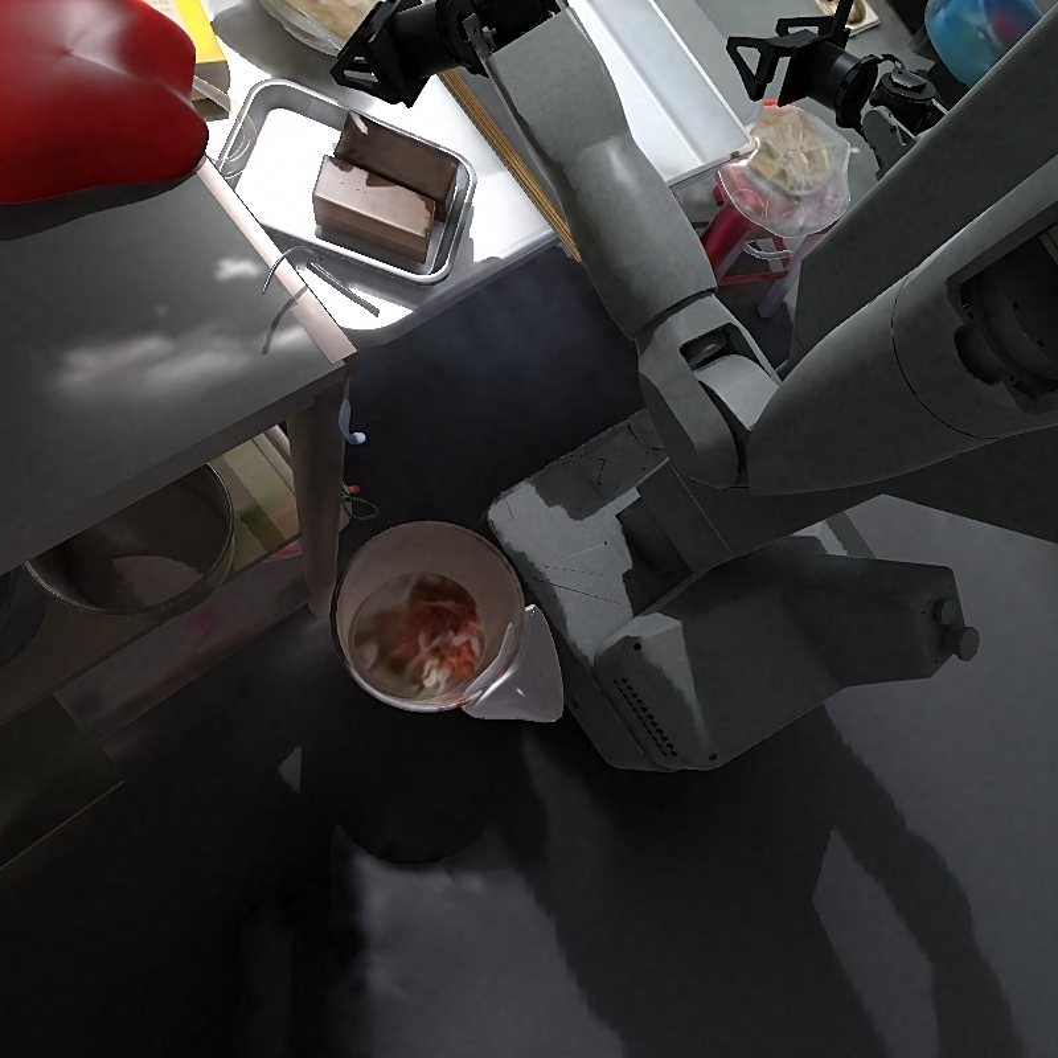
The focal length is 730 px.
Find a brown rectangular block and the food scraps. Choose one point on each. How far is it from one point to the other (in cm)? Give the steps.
Brown rectangular block: pixel (405, 225), depth ≈ 76.3 cm
Food scraps: pixel (402, 632), depth ≈ 111.1 cm
Offset in the image plane ≈ 48.5 cm
Depth offset = 111.1 − 76.3 = 34.8 cm
Total distance = √(offset in the image plane² + depth offset²) = √(48.5² + 34.8²) = 59.7 cm
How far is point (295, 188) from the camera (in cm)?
78.2
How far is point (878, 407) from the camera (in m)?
0.438
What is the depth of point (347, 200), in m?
0.748
